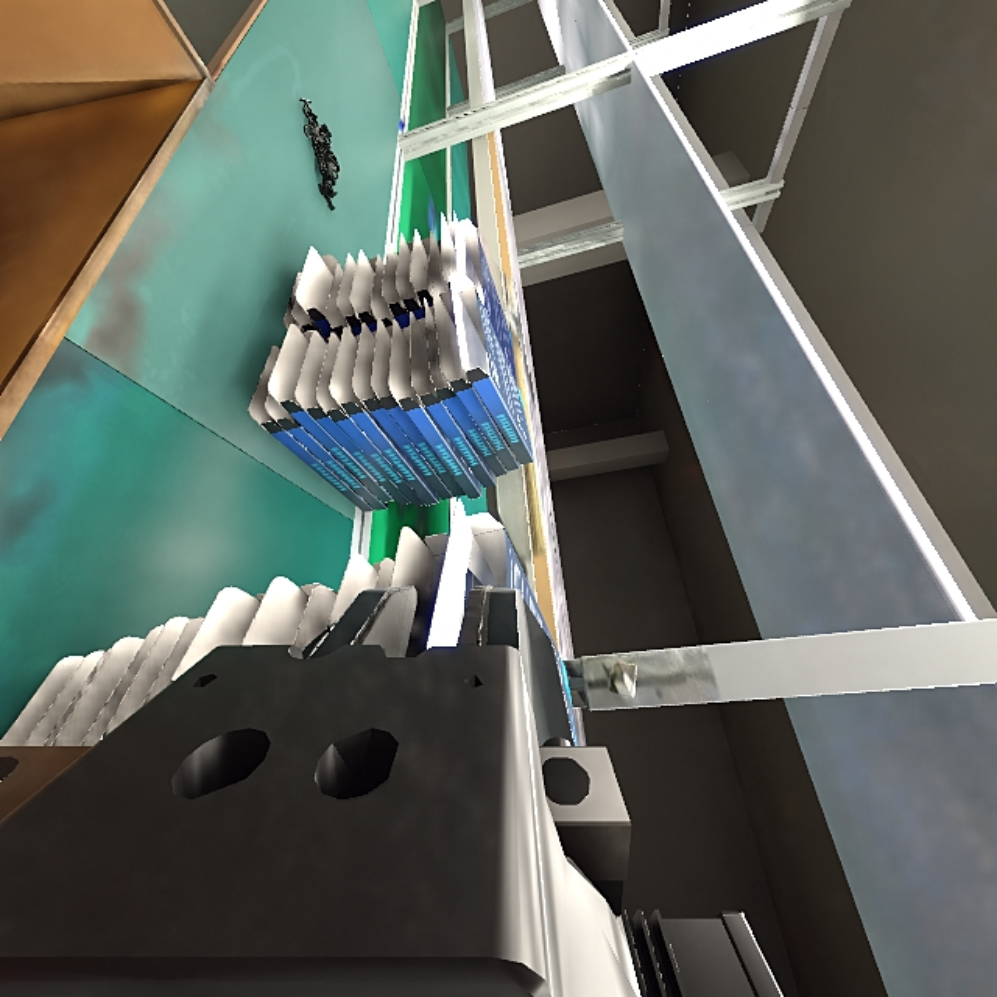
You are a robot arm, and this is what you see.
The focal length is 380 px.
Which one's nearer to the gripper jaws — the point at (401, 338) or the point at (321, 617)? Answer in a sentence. Closer one's the point at (321, 617).
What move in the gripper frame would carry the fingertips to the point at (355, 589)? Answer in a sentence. You'd move 0.046 m left, 0.017 m down and 0.037 m forward.
